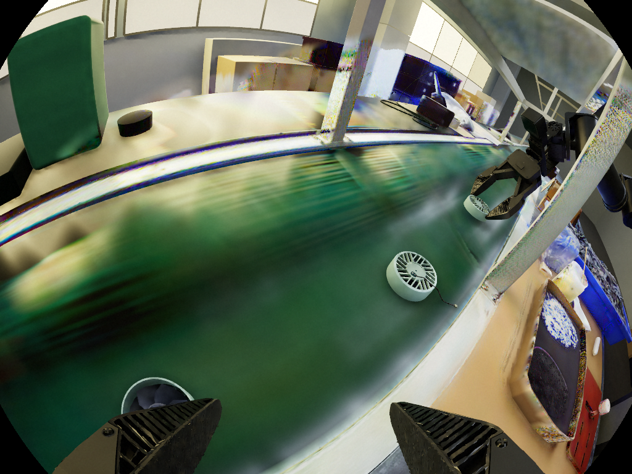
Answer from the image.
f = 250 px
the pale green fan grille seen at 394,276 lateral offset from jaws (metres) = 0.097 to the right
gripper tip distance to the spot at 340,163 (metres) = 0.440
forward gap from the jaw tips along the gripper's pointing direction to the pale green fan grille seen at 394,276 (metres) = 0.169
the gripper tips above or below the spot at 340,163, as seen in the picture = below
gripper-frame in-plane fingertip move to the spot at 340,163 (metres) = 0.055 to the right, then 0.252 up
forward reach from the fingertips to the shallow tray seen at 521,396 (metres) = 0.072
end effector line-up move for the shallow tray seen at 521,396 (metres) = 0.247 to the right, then 0.100 down
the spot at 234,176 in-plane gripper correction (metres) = 0.124 to the left, then 0.194 up
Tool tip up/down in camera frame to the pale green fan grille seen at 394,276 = up
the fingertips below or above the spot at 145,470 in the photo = above
